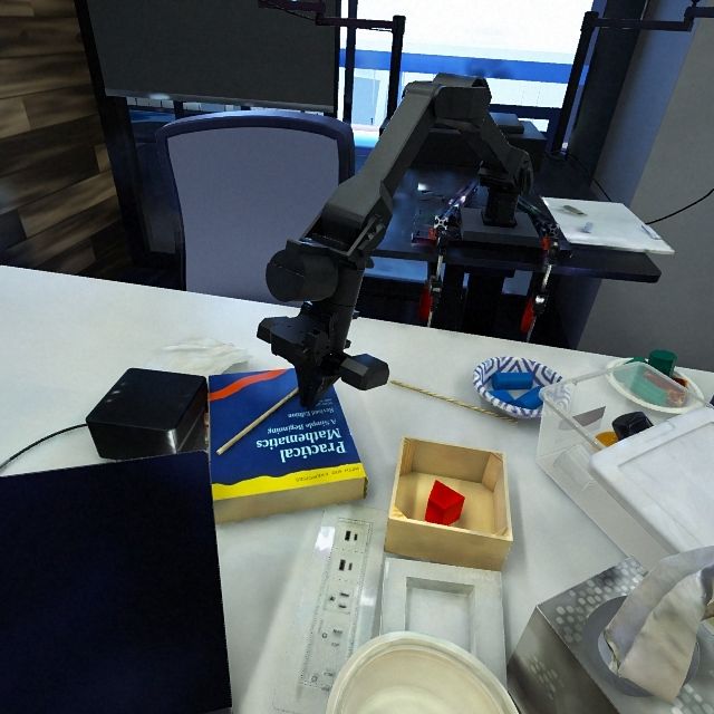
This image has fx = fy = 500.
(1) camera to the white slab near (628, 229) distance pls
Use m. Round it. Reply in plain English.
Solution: The white slab near (628, 229) is at a depth of 1.05 m.
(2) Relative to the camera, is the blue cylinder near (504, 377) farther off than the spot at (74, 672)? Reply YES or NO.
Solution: YES
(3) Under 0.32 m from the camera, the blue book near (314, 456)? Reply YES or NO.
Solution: NO
